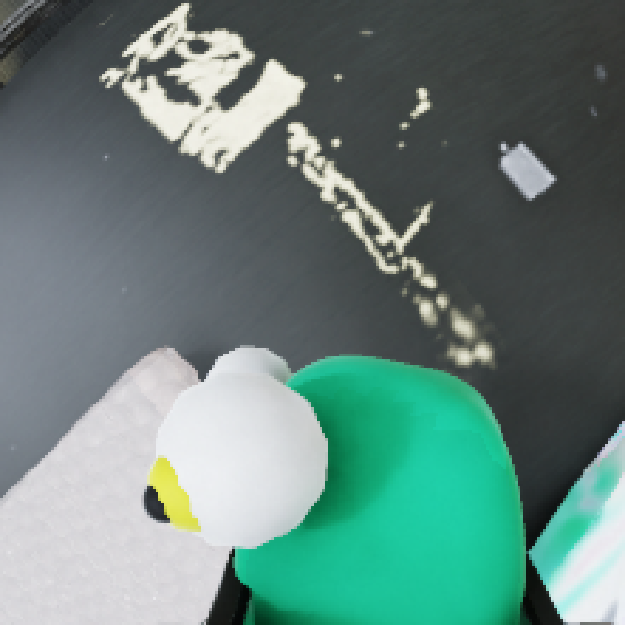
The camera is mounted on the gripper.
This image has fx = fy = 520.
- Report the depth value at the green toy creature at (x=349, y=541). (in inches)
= 2.7
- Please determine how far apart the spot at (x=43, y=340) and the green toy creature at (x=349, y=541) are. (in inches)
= 6.8
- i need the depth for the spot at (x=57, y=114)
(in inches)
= 7.8
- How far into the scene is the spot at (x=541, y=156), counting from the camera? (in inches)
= 7.2
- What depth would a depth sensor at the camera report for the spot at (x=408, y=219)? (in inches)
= 7.3
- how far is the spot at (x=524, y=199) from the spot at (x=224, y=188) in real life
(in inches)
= 4.4
